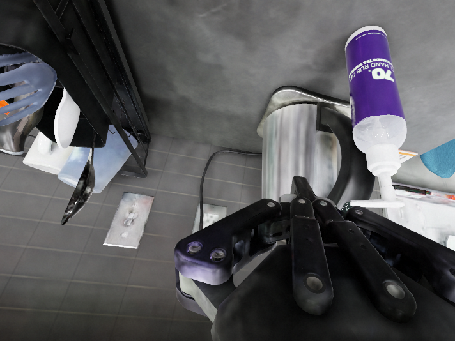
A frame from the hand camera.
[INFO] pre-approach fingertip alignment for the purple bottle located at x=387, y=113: 8.7 cm right, then 4.9 cm up
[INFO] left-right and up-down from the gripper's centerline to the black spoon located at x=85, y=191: 20.4 cm left, then 2.6 cm down
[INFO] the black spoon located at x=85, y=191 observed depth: 21.4 cm
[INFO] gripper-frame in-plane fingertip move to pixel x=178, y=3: 12.7 cm left, then 16.4 cm up
